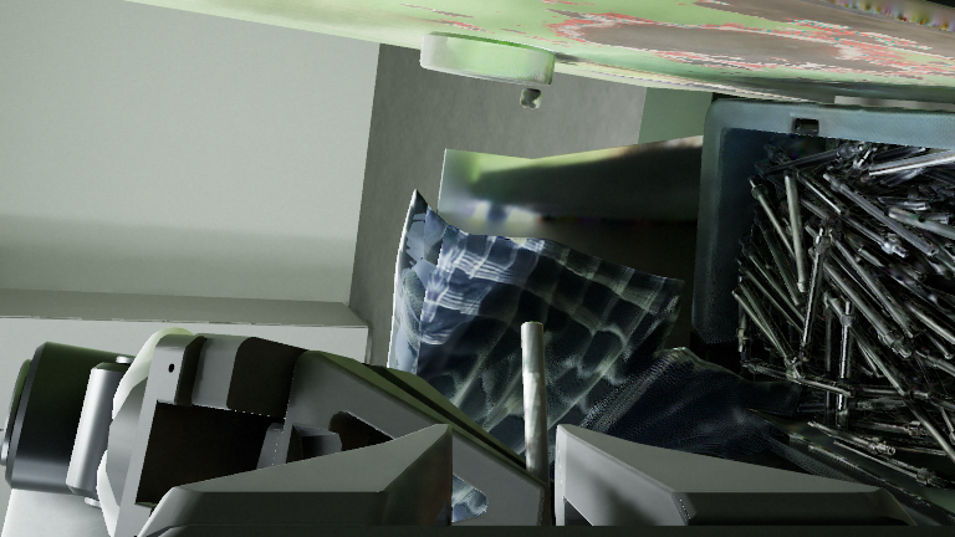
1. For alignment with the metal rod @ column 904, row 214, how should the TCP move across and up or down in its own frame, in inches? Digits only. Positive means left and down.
[-8.2, 1.1]
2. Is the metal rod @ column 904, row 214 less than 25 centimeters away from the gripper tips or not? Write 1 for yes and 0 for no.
0
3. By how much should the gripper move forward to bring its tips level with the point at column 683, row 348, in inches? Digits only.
15.4
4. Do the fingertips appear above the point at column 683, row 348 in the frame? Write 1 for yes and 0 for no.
0
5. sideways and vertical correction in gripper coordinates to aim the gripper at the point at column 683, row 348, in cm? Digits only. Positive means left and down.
[-12.1, 13.0]
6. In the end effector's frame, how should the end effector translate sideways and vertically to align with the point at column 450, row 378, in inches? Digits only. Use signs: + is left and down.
[0.8, 6.3]
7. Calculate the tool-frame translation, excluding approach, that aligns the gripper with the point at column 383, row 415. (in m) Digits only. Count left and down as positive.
[0.029, 0.034]
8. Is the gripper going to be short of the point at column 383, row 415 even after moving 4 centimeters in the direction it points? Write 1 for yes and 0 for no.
1
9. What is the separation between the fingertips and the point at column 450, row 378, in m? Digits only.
0.444
